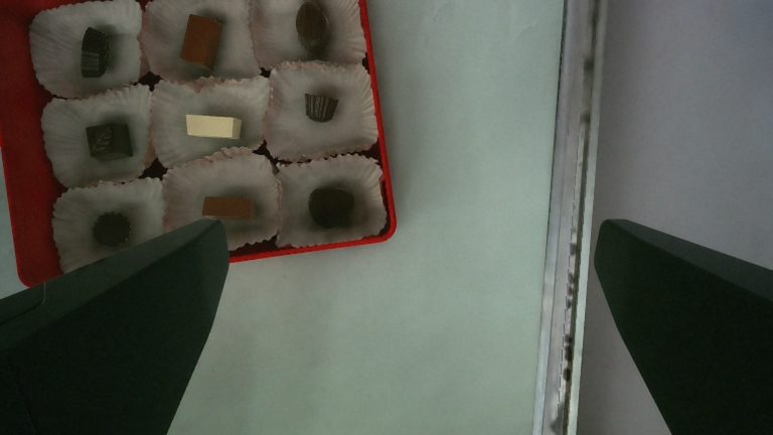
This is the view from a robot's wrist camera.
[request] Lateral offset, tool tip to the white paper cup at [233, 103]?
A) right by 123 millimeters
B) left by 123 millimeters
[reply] B) left by 123 millimeters
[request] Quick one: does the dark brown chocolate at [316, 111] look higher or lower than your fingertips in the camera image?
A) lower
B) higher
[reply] B) higher
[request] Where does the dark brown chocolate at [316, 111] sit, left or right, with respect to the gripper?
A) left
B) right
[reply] A) left
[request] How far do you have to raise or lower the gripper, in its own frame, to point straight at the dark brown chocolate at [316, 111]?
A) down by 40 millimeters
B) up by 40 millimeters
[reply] A) down by 40 millimeters
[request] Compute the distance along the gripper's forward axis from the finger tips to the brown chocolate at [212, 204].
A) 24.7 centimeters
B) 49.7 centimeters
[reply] A) 24.7 centimeters
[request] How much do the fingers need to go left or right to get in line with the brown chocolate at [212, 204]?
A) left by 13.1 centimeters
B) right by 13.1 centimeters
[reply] A) left by 13.1 centimeters
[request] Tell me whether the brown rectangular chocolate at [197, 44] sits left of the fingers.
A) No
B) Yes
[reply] B) Yes
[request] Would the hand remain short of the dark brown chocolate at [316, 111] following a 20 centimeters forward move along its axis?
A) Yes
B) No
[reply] A) Yes
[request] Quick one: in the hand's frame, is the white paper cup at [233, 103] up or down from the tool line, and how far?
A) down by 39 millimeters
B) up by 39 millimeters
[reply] A) down by 39 millimeters
